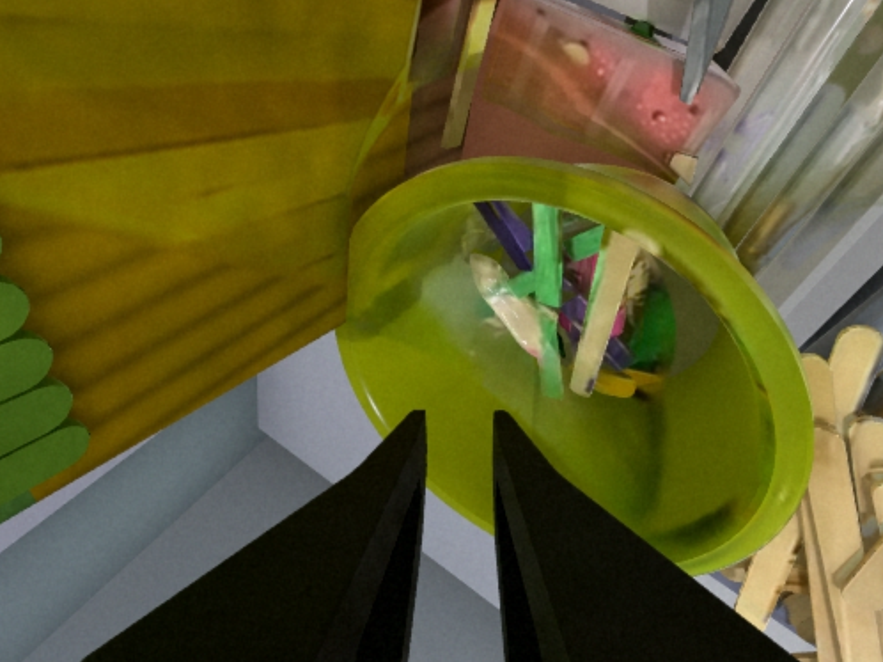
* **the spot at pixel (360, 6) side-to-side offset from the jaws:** 2.0 cm to the left
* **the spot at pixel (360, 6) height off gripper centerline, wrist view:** 8.5 cm up
